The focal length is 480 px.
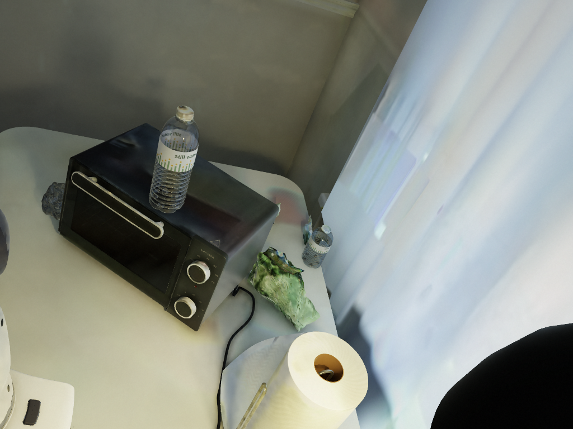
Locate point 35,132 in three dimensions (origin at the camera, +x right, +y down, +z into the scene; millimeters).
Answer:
(-633, -207, 1210)

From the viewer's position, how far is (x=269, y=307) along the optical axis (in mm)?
1040

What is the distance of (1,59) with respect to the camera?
58.47 inches

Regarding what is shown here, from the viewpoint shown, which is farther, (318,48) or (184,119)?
(318,48)

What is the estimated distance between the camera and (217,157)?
1.873m

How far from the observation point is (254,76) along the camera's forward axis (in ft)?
5.463

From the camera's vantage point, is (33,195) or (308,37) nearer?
(33,195)

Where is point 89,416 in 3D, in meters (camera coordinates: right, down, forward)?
(-0.310, 0.319, 0.755)

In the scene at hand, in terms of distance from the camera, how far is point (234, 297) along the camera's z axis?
3.373ft

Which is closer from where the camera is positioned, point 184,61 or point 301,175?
point 184,61

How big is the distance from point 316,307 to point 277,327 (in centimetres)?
12.0

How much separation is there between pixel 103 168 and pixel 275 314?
18.00 inches

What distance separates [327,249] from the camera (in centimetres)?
114.0

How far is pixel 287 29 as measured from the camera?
1.572 metres

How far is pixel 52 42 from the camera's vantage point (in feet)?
4.841

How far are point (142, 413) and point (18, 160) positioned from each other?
68.3cm

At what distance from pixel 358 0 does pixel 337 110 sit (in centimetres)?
35.5

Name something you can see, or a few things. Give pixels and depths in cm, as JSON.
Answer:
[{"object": "paper towel holder", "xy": [249, 409], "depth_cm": 67.5}, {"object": "green bag", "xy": [270, 275], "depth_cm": 99.2}, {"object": "water bottle", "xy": [184, 142], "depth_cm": 75.6}]
